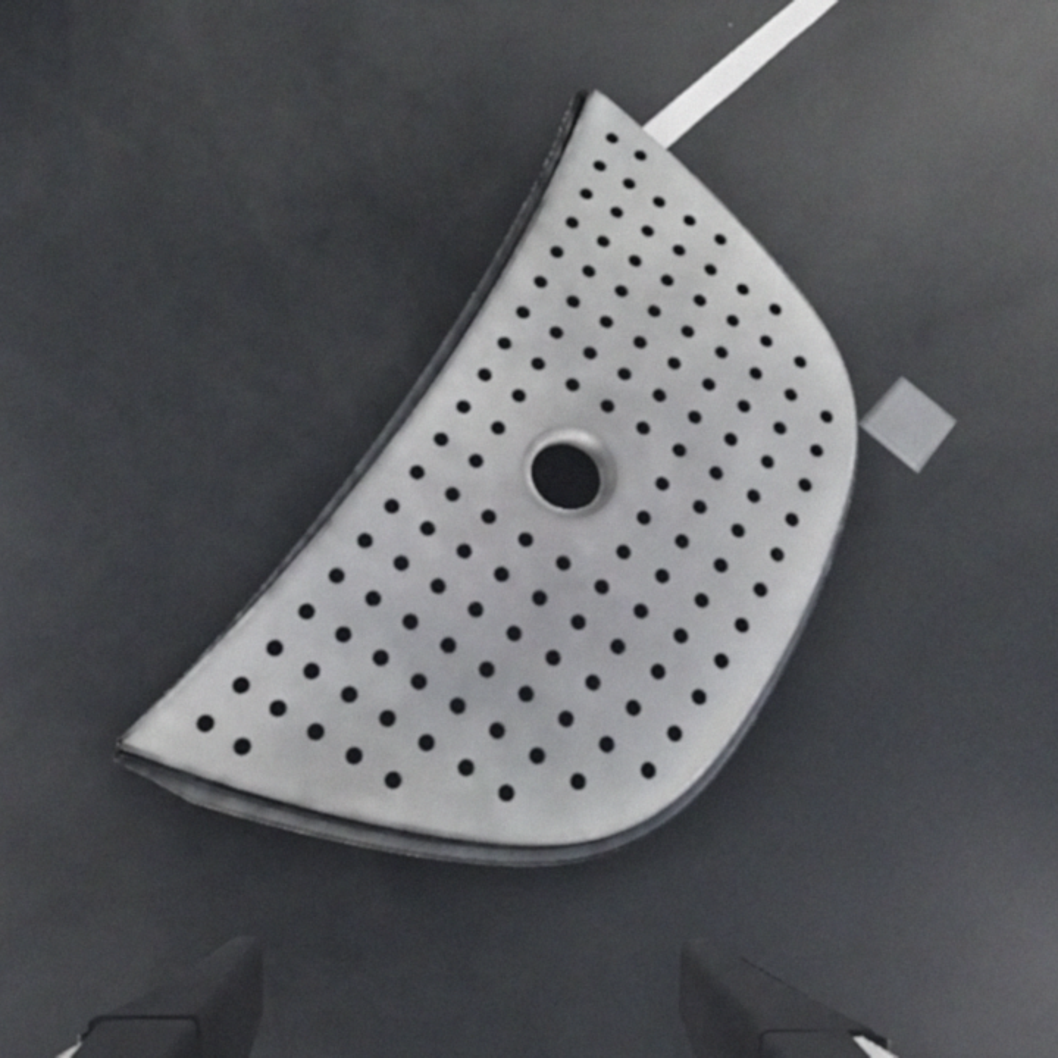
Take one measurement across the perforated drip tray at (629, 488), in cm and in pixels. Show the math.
True size ≈ 9.1 cm
Edge pixels: (390, 442), (753, 705)
Apparent size = √((753 - 390)² + (705 - 442)²) = 448 px
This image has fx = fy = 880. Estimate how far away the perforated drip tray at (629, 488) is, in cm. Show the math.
Depth = focal length × true size / apparent size = 880 × 9.1 / 448 = 17.9 cm
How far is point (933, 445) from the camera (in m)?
0.240
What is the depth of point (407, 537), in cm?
17.7
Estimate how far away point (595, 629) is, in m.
0.177
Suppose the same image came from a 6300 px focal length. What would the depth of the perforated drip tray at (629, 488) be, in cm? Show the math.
Depth = focal length × true size / apparent size = 6300 × 9.1 / 448 = 128.0 cm
